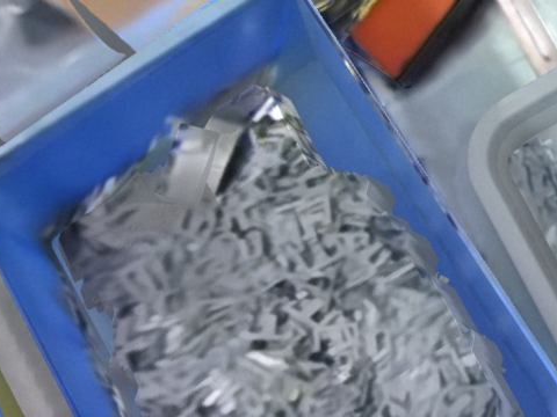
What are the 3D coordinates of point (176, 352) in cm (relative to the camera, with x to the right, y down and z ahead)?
(-5.5, 7.9, 153.3)

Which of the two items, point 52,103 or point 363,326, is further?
point 52,103

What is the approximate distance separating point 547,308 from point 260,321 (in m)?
0.154

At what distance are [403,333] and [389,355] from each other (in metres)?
0.014

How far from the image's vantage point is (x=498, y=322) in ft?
4.899

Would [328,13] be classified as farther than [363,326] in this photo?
Yes

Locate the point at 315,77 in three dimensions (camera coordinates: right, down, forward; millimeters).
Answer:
(21, -75, 1613)

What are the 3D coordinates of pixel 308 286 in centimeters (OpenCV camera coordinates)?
(1.6, 4.2, 152.2)

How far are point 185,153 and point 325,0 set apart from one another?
133mm

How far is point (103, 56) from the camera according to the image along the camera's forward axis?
1.605m

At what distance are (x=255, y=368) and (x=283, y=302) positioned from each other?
0.040 metres

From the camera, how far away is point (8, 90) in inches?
63.57

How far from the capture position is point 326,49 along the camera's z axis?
61.30 inches

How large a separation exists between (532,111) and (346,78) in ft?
0.340

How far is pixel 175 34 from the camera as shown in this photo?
155.6 centimetres

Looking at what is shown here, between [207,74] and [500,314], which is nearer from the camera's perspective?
[500,314]

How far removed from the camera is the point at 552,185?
1.531 m

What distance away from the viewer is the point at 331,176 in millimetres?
1547

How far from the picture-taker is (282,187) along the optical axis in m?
1.553

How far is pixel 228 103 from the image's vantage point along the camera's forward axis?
5.196 feet

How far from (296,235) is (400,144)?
89 millimetres
